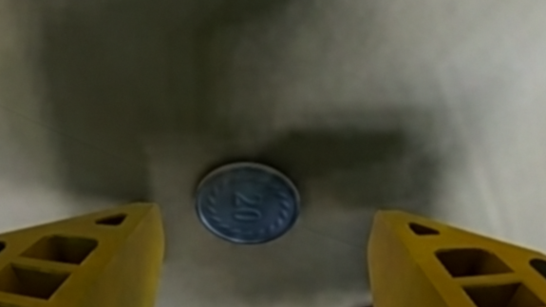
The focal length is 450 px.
1. open gripper how much for the coin at pixel [251, 195]?
2.4 centimeters
